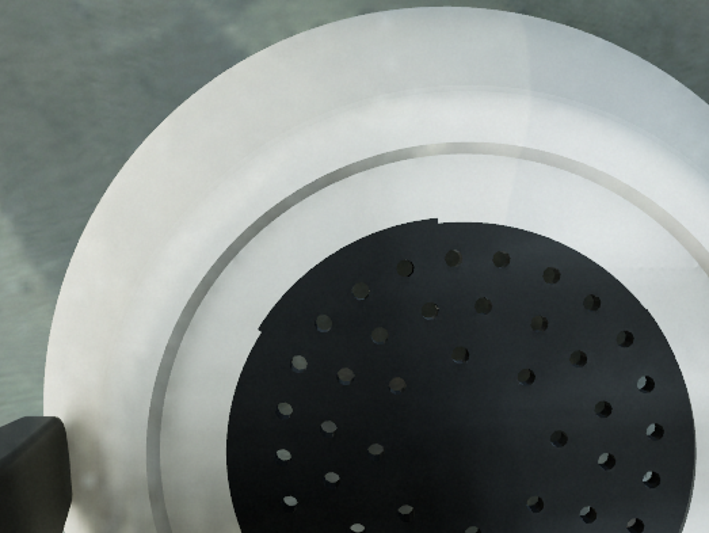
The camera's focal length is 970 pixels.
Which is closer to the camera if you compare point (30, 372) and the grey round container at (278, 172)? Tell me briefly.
The nearer one is the grey round container at (278, 172).

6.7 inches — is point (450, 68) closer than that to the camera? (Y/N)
Y

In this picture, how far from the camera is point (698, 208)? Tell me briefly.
Roughly 3.8 inches from the viewpoint.

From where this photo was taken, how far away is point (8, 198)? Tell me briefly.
9.8 inches.

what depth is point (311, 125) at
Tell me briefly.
Roughly 3.9 inches from the viewpoint.

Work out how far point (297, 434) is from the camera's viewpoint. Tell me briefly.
Approximately 3.9 inches.

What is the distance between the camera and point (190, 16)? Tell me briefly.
Maybe 9.9 inches.

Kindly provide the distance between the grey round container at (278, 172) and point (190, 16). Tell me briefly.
I get 6.5 inches.

